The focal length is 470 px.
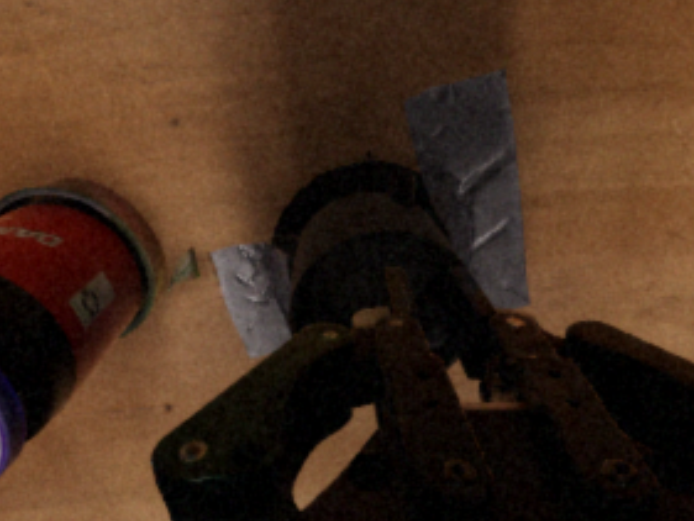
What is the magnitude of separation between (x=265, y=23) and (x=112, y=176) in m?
0.103

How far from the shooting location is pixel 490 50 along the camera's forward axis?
0.227 metres

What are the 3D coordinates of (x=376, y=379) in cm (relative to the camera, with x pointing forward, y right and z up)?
(12.7, 0.8, -3.4)

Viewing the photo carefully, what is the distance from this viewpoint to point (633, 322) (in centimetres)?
28.1

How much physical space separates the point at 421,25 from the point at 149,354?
0.223 metres

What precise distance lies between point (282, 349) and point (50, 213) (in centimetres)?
14.8

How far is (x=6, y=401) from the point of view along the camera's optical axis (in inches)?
5.17

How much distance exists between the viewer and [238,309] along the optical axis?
26.5 cm

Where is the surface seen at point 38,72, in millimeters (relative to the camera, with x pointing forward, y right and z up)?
(220, -139, 81)

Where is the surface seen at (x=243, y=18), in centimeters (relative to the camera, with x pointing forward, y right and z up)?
(21.7, -4.6, 10.2)

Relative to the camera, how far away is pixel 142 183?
239 mm

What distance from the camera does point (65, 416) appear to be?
11.21 inches

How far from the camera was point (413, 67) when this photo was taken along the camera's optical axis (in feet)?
0.747

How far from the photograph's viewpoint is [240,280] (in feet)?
0.848

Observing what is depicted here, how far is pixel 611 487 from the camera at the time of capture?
7.0 cm

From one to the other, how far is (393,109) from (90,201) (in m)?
0.146
